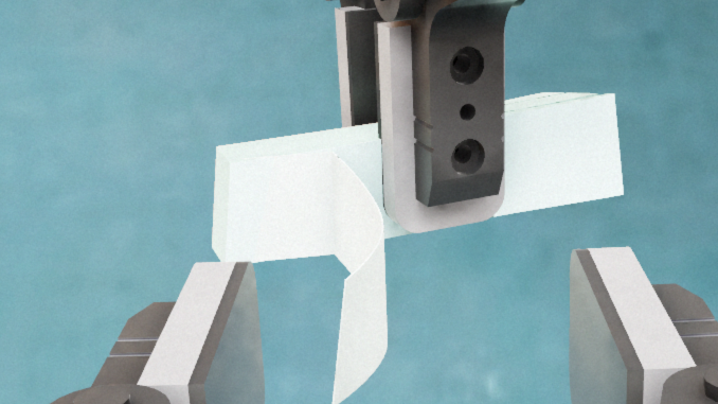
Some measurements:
Give me the fingertip distance to the surface at x=339, y=361.
(A) 0.02 m
(B) 0.10 m
(C) 0.04 m
(A) 0.02 m
lateral delta fingertips to the surface at x=591, y=181
(A) right 0.03 m
(B) left 0.03 m
(A) right 0.03 m
depth of the surface at x=591, y=181
(A) 0.52 m
(B) 0.24 m
(B) 0.24 m
How far away along the pointing direction is the surface at x=357, y=280 from the gripper fingertips? (Unit: m)
0.02 m
